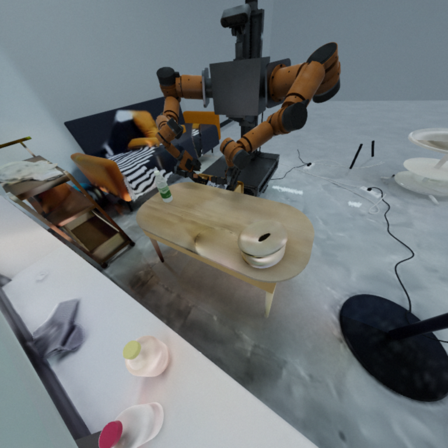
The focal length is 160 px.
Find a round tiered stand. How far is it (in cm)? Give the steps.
Pixel: (423, 174)
Edge pixels: (412, 190), (443, 127)
Apparent size = sqrt((443 - 412)**2 + (190 - 127)**2) = 70 px
Actual size ~ 68.2 cm
Distance from the camera = focal length * actual size / apparent size = 160 * 68.2 / 70 = 155.9 cm
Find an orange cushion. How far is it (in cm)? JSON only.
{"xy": [150, 141], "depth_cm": 191.9}
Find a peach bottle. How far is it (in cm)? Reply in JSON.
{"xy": [142, 362], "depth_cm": 40.1}
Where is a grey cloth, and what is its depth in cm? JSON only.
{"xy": [55, 336], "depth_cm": 56.9}
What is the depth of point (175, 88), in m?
1.119
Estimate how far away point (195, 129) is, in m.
2.371
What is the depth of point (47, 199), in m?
1.031
